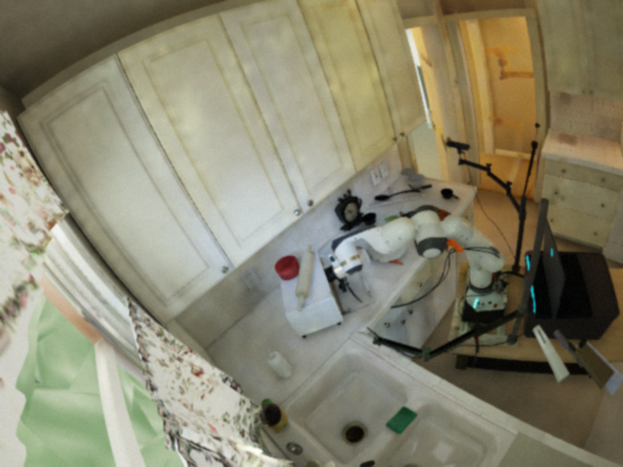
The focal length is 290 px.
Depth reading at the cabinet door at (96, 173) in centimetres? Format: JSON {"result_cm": 71.8}
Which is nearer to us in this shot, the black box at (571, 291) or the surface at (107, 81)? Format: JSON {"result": "surface at (107, 81)"}
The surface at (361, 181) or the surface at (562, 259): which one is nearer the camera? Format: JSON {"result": "surface at (562, 259)"}
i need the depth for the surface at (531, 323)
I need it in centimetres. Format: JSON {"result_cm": 100.9}
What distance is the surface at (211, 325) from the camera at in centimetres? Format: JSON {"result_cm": 148.1}
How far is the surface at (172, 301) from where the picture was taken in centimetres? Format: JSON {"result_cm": 99.4}
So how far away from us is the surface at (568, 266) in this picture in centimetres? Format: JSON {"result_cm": 101.1}
